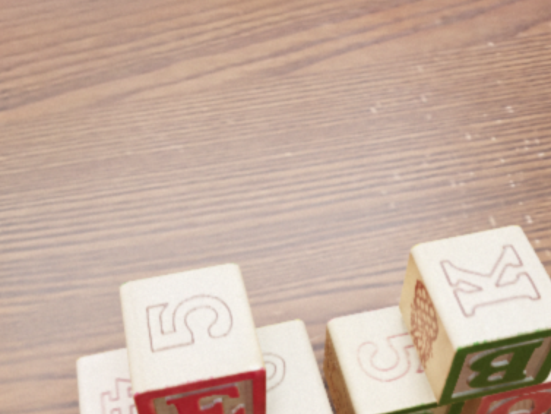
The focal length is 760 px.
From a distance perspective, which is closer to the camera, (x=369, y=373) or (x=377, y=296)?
(x=369, y=373)

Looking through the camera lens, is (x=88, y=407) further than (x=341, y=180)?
No

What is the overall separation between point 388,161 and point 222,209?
0.07 m

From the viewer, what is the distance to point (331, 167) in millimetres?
291

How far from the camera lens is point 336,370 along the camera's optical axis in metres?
0.21

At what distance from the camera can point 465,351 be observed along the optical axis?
0.17m

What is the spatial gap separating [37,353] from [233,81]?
143 millimetres

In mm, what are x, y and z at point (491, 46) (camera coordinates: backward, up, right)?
(-338, 71, 95)

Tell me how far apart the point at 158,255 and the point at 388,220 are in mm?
82

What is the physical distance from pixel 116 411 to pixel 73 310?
0.06m

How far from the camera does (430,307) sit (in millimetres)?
185

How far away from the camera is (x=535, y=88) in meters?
0.32

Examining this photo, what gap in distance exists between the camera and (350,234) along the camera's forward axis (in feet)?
0.89

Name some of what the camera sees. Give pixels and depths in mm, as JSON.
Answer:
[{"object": "cream cube", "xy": [200, 329], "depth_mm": 175}, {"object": "letter cube", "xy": [388, 392], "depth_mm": 198}]

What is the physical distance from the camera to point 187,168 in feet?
0.96

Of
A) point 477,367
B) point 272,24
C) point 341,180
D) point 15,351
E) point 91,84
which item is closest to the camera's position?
point 477,367

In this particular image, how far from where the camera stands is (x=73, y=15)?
1.170 ft

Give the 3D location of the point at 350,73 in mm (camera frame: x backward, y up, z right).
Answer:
(-327, 57, 32)
